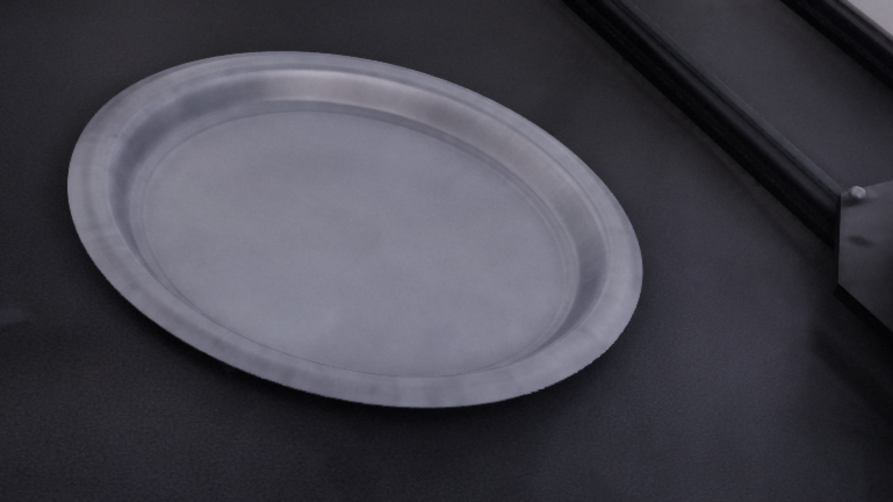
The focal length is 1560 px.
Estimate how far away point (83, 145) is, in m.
0.694
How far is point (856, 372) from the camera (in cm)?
74.3
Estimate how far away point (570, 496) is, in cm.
62.8
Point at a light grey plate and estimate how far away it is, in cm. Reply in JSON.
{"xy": [377, 193], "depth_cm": 75.1}
